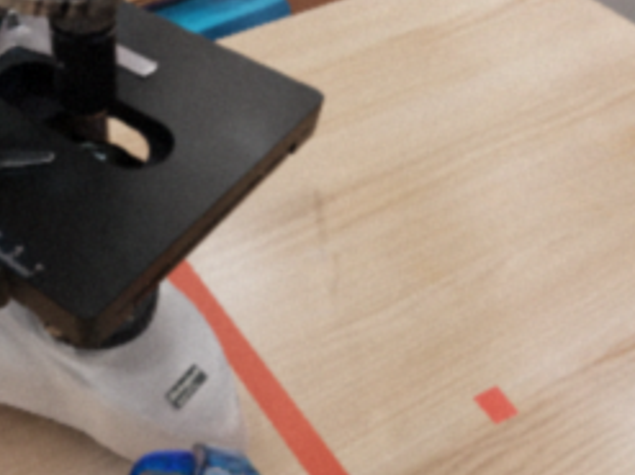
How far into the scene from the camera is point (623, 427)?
42.7 cm

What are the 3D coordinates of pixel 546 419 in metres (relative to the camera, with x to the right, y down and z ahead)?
(0.127, 0.110, 0.418)

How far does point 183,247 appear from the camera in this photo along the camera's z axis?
21.1cm

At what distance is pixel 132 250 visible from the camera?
0.196 m

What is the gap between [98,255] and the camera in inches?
7.54

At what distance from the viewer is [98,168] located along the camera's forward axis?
0.217 m

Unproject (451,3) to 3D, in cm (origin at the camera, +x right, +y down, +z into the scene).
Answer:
(11.5, -22.3, 72.5)

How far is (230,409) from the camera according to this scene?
316 millimetres

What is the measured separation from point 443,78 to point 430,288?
243mm

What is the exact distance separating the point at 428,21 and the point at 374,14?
0.166ft

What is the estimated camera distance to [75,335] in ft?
0.600

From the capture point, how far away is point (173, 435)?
29.8 cm

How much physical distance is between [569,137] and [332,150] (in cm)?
19.7

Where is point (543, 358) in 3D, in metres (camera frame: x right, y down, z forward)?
(0.133, 0.079, 0.449)

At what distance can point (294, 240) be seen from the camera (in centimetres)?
47.0

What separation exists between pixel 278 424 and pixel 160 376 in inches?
3.69
